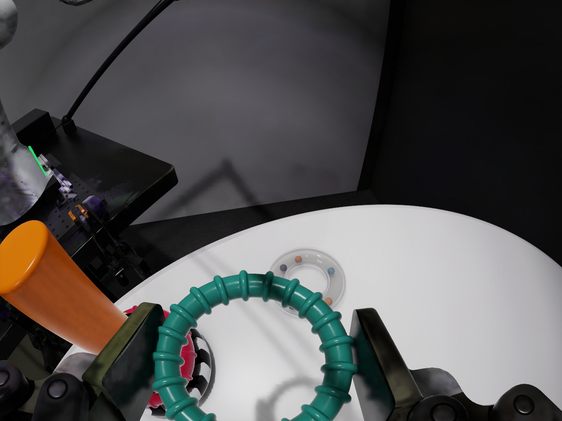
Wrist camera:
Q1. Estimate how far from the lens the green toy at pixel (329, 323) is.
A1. 7.2 centimeters

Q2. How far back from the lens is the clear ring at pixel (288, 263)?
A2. 26.7 centimeters

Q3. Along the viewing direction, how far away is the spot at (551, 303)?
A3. 20.9 centimeters

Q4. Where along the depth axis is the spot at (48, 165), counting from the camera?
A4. 43.8 centimeters

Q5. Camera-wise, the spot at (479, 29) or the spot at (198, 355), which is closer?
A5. The spot at (198, 355)

